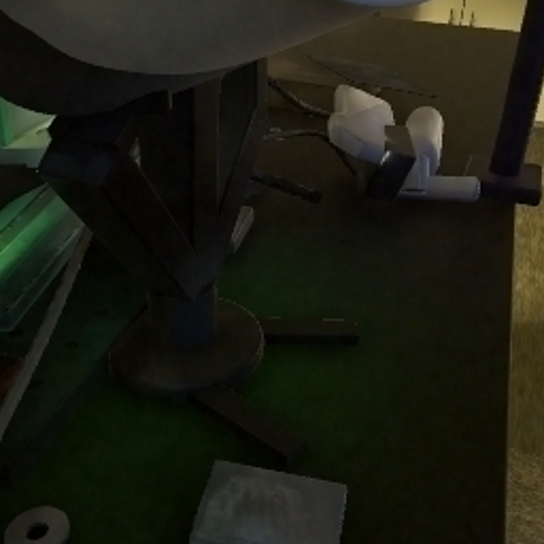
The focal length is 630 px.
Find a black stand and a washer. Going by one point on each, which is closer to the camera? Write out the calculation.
Black stand: at (202, 181), depth ≈ 23.0 cm
Washer: at (60, 525), depth ≈ 19.8 cm
Compare the depths: 19.8 < 23.0
Answer: washer
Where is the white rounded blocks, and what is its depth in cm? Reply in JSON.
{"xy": [355, 117], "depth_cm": 39.8}
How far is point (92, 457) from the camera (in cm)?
22.6
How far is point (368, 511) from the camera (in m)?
0.213
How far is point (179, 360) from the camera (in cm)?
25.8
